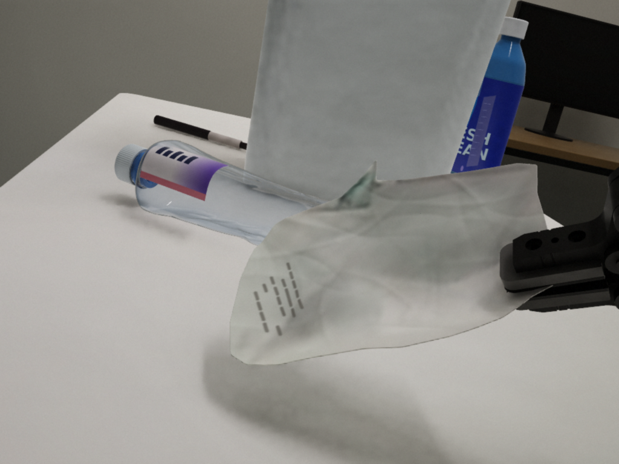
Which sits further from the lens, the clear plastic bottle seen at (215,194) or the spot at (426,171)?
the spot at (426,171)
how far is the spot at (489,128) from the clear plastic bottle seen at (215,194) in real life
590 mm
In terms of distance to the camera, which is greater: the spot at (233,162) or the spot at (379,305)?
the spot at (233,162)
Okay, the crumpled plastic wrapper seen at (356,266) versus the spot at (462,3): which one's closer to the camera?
the crumpled plastic wrapper seen at (356,266)
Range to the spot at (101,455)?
246 mm
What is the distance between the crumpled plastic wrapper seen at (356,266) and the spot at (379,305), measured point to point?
26 mm
